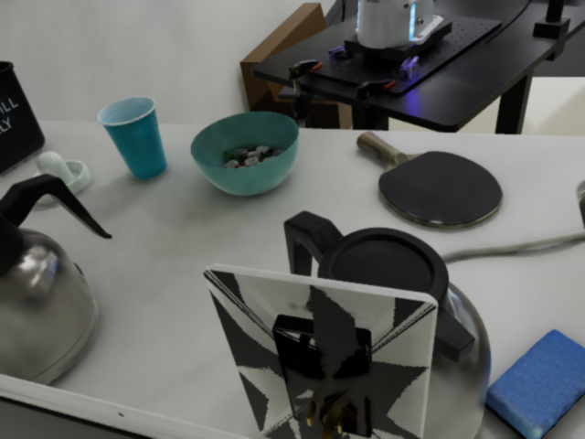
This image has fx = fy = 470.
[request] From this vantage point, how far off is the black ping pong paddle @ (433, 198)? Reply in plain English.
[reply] Approximately 63.7 cm.
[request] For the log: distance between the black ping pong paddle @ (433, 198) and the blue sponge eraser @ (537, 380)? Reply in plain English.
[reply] It comes to 28.6 cm.
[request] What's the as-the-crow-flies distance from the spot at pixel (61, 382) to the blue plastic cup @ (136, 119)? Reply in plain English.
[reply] Somewhere around 39.0 cm.
